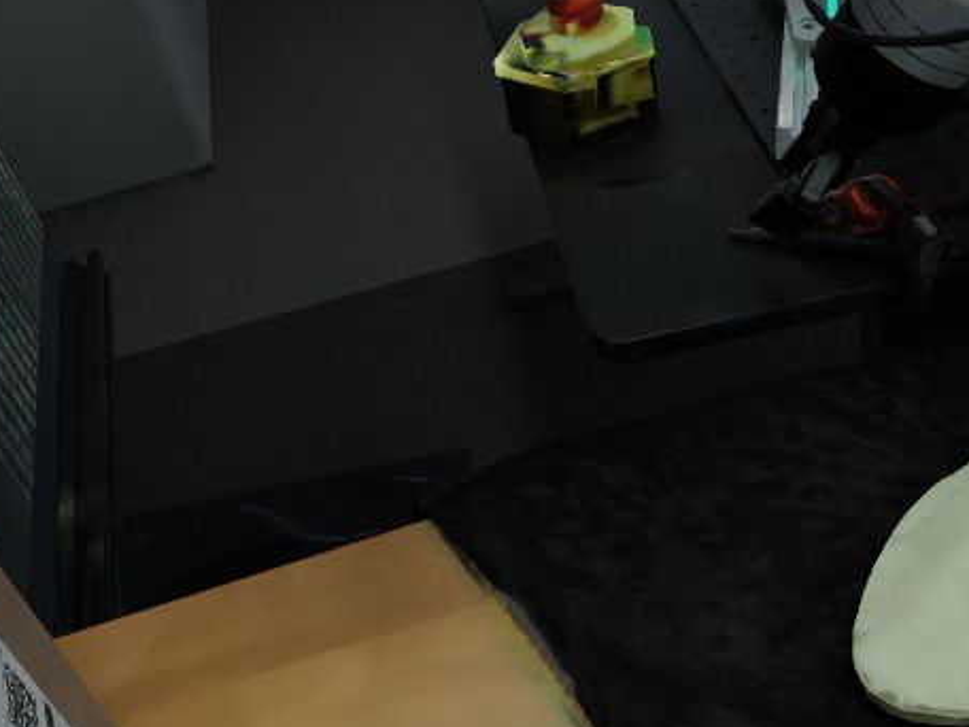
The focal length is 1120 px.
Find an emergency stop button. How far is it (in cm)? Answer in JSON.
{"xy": [557, 94], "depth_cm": 80.9}
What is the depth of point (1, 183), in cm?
205.6
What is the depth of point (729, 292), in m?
0.688
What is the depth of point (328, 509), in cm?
175.9
